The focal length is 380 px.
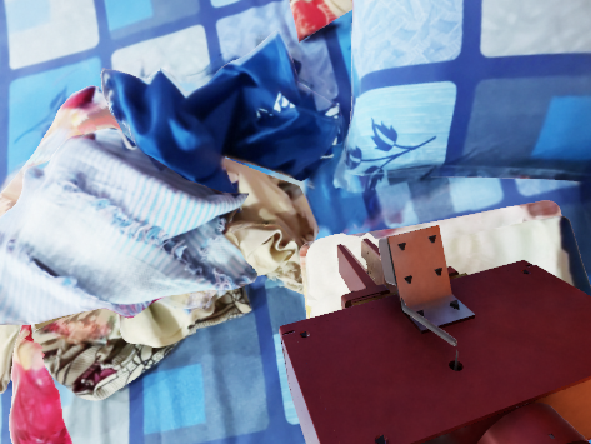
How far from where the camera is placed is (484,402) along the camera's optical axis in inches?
4.90

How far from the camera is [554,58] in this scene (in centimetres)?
46.1

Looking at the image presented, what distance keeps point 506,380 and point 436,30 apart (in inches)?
19.88

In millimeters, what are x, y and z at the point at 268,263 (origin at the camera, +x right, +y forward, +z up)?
(-38, 523, -58)

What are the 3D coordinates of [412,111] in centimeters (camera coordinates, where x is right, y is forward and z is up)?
(16.6, 53.1, 15.4)

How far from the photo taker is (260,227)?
0.537 metres

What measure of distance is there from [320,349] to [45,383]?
51.0 centimetres

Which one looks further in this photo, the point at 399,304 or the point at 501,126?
the point at 501,126

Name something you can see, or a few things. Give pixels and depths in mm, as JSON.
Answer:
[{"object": "dark blue cloth", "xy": [228, 108], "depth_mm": 617}, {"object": "striped shirt", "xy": [119, 232], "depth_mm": 479}, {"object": "red cloth", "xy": [40, 399], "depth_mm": 495}]

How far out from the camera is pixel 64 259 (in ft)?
1.635

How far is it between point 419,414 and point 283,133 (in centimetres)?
51.5

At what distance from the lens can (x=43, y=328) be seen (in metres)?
0.569

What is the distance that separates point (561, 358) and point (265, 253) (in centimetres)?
40.4

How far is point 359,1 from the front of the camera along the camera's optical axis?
584 mm

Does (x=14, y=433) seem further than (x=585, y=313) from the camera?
Yes

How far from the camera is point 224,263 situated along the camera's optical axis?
1.716 ft

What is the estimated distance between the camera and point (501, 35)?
18.88 inches

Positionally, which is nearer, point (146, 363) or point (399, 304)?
point (399, 304)
